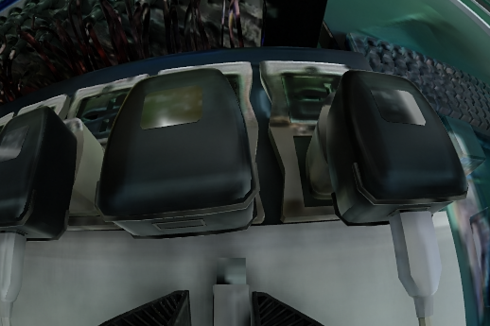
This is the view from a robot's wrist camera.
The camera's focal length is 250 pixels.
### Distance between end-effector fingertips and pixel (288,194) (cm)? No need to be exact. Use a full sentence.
The straight-line distance between the gripper tips and pixel (288,194) is 6 cm.

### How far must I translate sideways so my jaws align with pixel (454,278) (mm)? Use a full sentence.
With respect to the gripper tips, the lateral displacement of pixel (454,278) is 119 mm to the right.

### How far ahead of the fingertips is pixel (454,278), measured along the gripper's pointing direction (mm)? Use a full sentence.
The gripper's remaining advance to be level with pixel (454,278) is 6 mm.

